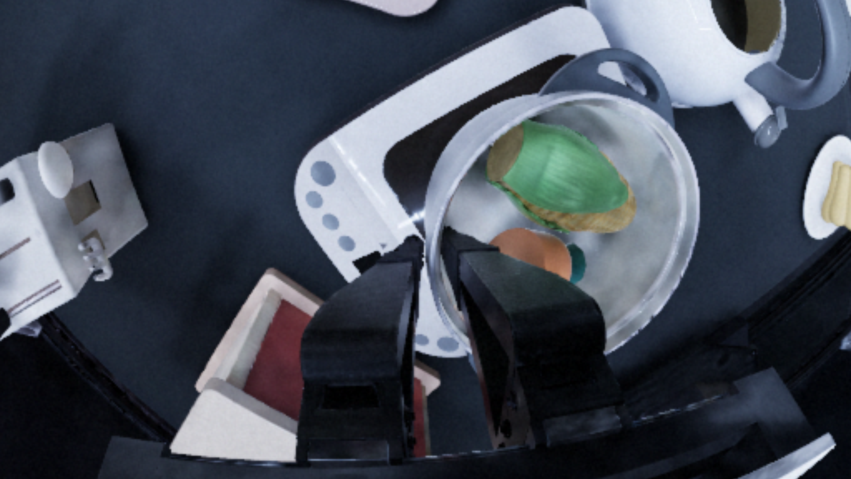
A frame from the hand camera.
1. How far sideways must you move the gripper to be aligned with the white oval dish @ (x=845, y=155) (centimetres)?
Best guess: 38.2 cm right.
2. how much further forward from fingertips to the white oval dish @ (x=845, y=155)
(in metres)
Estimated 0.075 m.
